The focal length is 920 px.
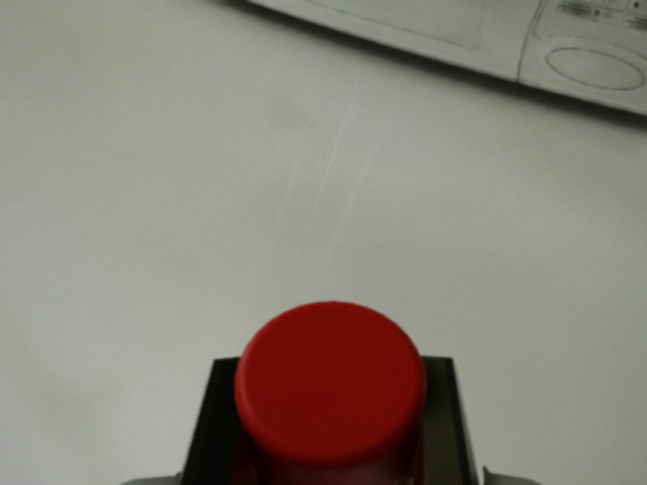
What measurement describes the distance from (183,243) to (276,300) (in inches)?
2.98

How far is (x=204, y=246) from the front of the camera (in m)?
0.571

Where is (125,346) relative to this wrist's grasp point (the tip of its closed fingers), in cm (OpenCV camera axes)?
(-11.4, 3.3, 37.4)

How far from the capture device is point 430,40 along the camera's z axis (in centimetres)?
63.8

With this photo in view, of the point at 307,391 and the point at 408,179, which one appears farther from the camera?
the point at 408,179

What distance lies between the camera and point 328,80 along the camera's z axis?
26.24 inches

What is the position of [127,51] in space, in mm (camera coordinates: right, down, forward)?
(-148, -145, 701)

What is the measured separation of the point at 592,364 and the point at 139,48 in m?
0.411

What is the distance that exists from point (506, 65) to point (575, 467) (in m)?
0.285

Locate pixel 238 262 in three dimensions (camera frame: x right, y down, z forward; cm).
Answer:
(-5.2, 1.2, 56.1)

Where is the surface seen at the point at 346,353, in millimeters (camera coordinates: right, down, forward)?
(3, 16, 135)

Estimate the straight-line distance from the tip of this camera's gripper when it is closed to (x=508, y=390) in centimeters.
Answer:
35.9

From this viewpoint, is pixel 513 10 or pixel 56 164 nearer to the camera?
pixel 513 10

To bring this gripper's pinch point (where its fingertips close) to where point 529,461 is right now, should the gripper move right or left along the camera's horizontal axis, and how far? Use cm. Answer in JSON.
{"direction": "right", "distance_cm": 10.4}

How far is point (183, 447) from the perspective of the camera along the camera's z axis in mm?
482

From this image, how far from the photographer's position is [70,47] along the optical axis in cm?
70.7

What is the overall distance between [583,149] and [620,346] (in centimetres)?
15.7

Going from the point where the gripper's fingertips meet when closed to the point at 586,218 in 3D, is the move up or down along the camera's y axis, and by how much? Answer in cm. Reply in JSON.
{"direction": "up", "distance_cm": 4.1}

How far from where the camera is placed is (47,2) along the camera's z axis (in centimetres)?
74.6

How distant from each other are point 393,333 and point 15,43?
650mm

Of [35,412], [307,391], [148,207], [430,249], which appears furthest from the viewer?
[148,207]

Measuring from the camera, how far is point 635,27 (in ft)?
1.827

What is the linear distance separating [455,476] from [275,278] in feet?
1.428

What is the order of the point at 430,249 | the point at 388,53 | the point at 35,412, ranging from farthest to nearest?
the point at 388,53 → the point at 430,249 → the point at 35,412

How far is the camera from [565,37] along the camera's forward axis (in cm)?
58.4

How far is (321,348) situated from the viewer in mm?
135

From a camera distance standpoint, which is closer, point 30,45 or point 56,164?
point 56,164
